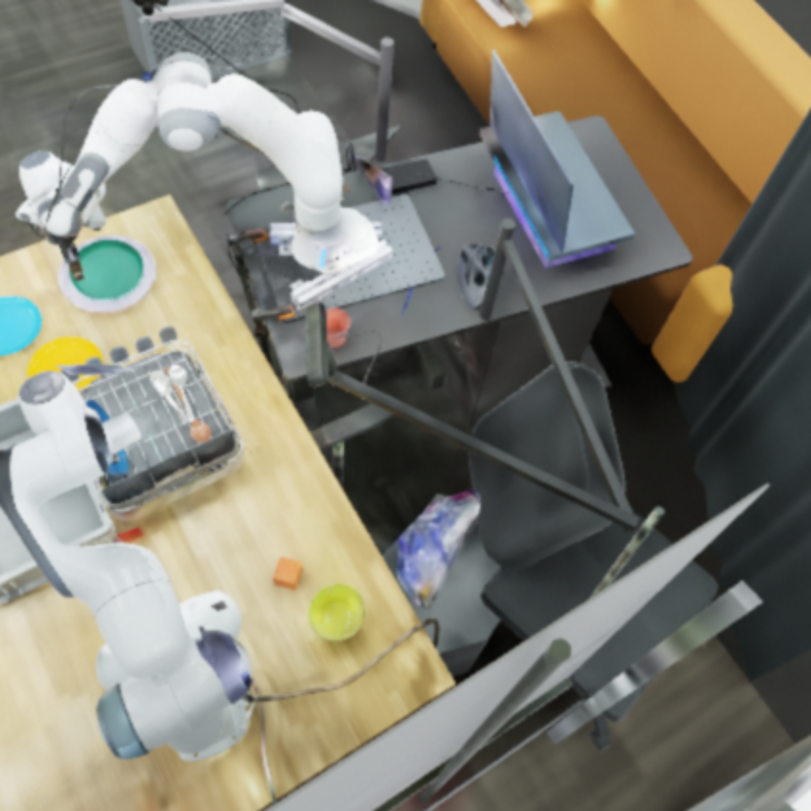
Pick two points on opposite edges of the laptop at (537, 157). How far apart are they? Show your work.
True span ≈ 53.2 cm
Opposite edges: (492, 81), (593, 249)
Apparent span = √((593 - 492)² + (249 - 81)²) = 196 px
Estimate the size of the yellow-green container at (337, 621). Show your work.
True span ≈ 11.9 cm
Opposite edges: (336, 584), (336, 641)
Apparent span = 641 - 584 = 57 px
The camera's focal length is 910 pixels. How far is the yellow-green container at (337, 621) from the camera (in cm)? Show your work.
Depth = focal length × true span / apparent span = 910 × 11.9 / 57 = 190.0 cm
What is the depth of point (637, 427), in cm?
314.2
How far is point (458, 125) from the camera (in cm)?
381.9
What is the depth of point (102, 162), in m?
1.892
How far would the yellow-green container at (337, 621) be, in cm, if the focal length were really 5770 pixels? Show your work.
Depth = focal length × true span / apparent span = 5770 × 11.9 / 57 = 1204.6 cm
